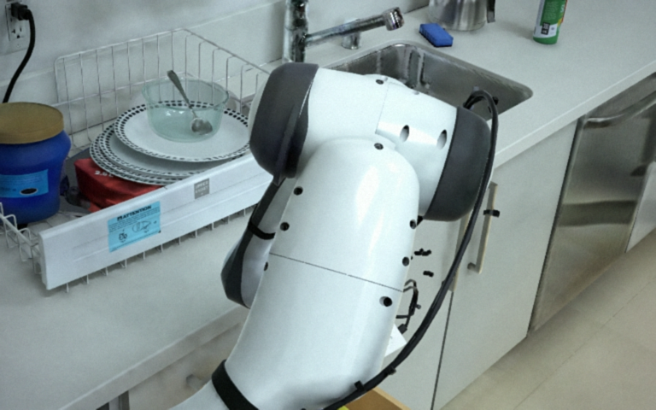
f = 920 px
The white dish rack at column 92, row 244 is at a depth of 140 centimetres.
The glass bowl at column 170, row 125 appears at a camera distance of 164 centimetres.
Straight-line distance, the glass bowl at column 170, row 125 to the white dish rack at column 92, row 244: 32 centimetres.
